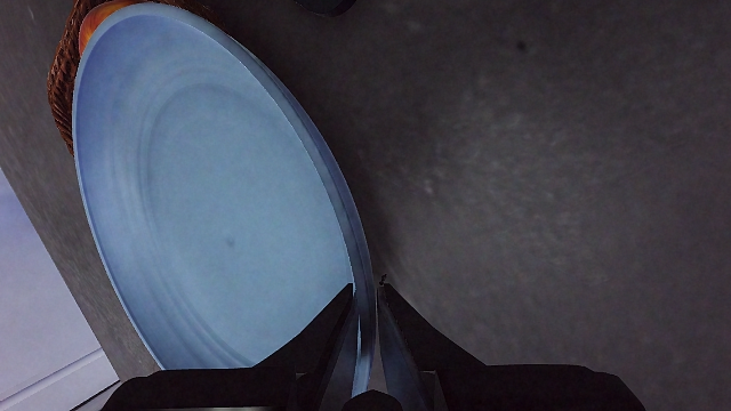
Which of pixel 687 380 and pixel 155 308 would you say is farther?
pixel 155 308

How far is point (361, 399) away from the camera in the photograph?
0.240 ft

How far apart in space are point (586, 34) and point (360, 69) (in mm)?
115

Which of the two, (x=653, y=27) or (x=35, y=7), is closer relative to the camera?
(x=653, y=27)

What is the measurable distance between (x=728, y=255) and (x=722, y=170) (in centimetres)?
3.6

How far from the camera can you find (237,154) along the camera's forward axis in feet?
0.538

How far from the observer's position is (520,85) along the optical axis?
18.2 centimetres

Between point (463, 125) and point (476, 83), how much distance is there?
2.1 centimetres

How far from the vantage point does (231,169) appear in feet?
0.555

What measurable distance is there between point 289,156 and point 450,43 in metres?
0.106

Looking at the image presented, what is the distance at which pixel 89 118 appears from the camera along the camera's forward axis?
19.4 centimetres

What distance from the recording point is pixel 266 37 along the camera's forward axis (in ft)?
0.836

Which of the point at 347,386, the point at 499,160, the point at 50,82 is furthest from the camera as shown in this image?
the point at 50,82

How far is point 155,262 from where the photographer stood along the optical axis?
0.234 meters

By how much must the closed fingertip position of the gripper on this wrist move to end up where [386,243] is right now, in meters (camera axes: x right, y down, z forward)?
(0.013, -0.007, 0.121)

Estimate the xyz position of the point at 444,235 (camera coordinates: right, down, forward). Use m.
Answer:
(0.047, 0.018, 0.229)

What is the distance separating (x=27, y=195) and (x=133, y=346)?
11.86 inches

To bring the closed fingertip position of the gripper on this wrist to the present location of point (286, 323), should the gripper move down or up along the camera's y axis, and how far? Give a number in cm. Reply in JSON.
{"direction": "down", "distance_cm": 2.2}

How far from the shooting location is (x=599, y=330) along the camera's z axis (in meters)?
0.198

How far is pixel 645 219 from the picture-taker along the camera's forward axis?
0.172 m

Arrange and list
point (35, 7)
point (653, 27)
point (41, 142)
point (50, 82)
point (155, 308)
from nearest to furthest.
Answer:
point (653, 27), point (155, 308), point (50, 82), point (35, 7), point (41, 142)

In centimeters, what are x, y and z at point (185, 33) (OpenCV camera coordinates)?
(-6.5, -6.3, 14.0)

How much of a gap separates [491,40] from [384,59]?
59 mm

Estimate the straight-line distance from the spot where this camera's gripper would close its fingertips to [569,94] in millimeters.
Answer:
128

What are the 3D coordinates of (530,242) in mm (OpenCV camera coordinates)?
(87, 20, 203)

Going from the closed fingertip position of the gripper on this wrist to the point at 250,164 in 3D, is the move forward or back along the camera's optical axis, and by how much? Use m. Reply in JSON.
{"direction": "forward", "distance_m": 0.027}

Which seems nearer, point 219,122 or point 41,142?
point 219,122
